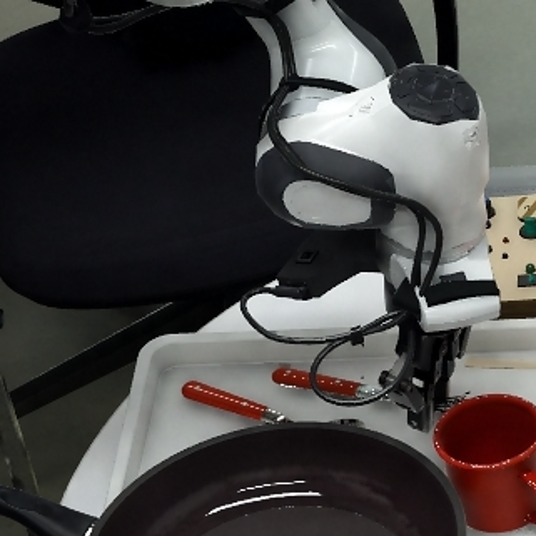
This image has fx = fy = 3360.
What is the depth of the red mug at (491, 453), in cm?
275.6
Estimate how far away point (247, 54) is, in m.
3.744
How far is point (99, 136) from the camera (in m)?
3.668
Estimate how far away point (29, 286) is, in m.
3.535
